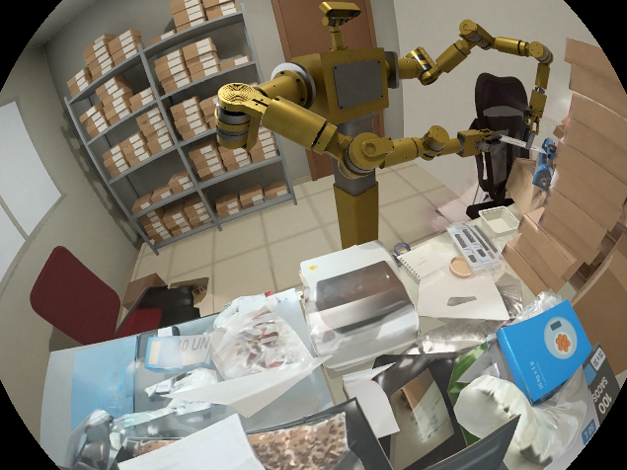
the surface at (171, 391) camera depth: 0.422 metres
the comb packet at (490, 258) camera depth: 0.585 metres
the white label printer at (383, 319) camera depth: 0.385 metres
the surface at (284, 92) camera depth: 0.567 metres
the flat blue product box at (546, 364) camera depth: 0.203 metres
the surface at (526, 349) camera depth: 0.240 metres
